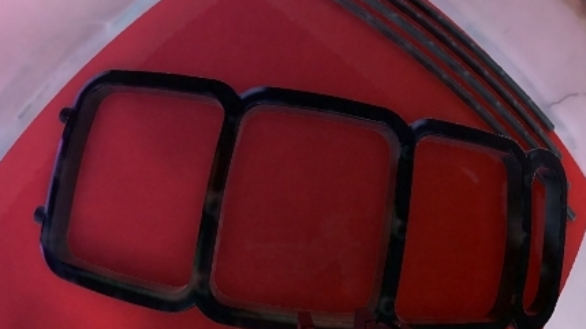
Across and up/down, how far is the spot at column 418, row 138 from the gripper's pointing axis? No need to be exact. Right: 8cm and up: 12cm.
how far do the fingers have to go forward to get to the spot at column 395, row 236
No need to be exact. 4cm.
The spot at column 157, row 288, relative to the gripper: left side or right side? Left.
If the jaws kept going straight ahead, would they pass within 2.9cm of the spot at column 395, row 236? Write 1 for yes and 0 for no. 0
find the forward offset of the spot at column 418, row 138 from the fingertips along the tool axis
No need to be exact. 5cm.
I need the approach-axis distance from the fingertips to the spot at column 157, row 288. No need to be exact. 4cm.
